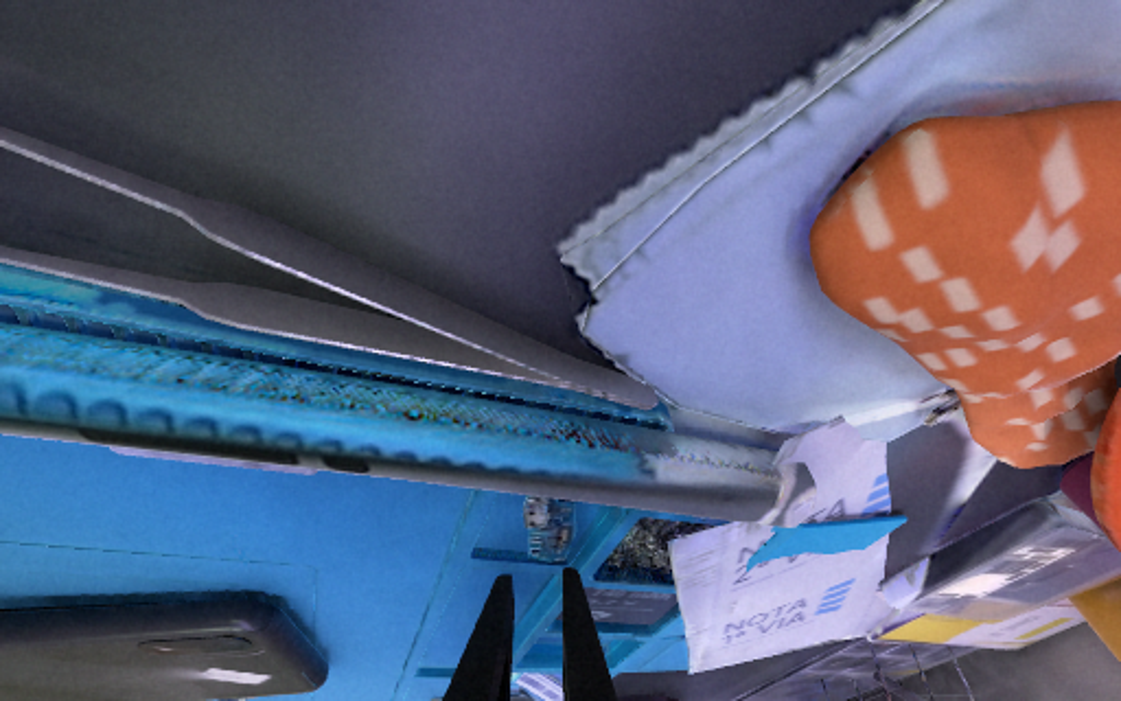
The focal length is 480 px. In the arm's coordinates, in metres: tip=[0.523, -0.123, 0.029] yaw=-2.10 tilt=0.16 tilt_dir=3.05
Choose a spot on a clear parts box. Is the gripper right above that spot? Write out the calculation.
Clear parts box: pixel (1052, 546)
Where the gripper would land: (536, 521)
Error right in the picture ≈ 0.162 m
Error up in the picture ≈ -0.031 m
Picture right, in the arm's axes = (cos(yaw), sin(yaw)) = (cos(-2.10), sin(-2.10)) = (-0.505, -0.863)
Picture up, in the arm's axes = (-sin(yaw), cos(yaw)) = (0.863, -0.505)
Move = error right × picture right + error up × picture up = 0.162 × (-0.505, -0.863) + (-0.031) × (0.863, -0.505) = (-0.109, -0.124) m
Goal = tip + move = (0.523, -0.123) + (-0.109, -0.124) = (0.414, -0.247) m
Length of the move = √((-0.109)² + (-0.124)²) = 0.165 m
Lined up (within 0.02 m)? 0.165 ≥ 0.02, so no
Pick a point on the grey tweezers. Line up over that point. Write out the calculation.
Grey tweezers: pixel (487, 347)
Where the gripper would land: (536, 521)
Error right in the picture ≈ -0.006 m
Error up in the picture ≈ 0.061 m
Picture right, in the arm's axes = (cos(yaw), sin(yaw)) = (cos(-2.10), sin(-2.10)) = (-0.505, -0.863)
Picture up, in the arm's axes = (-sin(yaw), cos(yaw)) = (0.863, -0.505)
Move = error right × picture right + error up × picture up = -0.006 × (-0.505, -0.863) + 0.061 × (0.863, -0.505) = (0.056, -0.026) m
Goal = tip + move = (0.523, -0.123) + (0.056, -0.026) = (0.579, -0.149) m
Length of the move = √(0.056² + (-0.026)²) = 0.062 m
Lined up before moving (within 0.02 m)? 0.062 ≥ 0.02, so no
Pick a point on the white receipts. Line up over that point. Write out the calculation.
White receipts: pixel (754, 610)
Where the gripper would land: (536, 521)
Error right in the picture ≈ 0.074 m
Error up in the picture ≈ -0.062 m
Picture right, in the arm's axes = (cos(yaw), sin(yaw)) = (cos(-2.10), sin(-2.10)) = (-0.505, -0.863)
Picture up, in the arm's axes = (-sin(yaw), cos(yaw)) = (0.863, -0.505)
Move = error right × picture right + error up × picture up = 0.074 × (-0.505, -0.863) + (-0.062) × (0.863, -0.505) = (-0.091, -0.033) m
Goal = tip + move = (0.523, -0.123) + (-0.091, -0.033) = (0.432, -0.156) m
Length of the move = √((-0.091)² + (-0.033)²) = 0.097 m
Lined up before moving (within 0.02 m)? 0.097 ≥ 0.02, so no
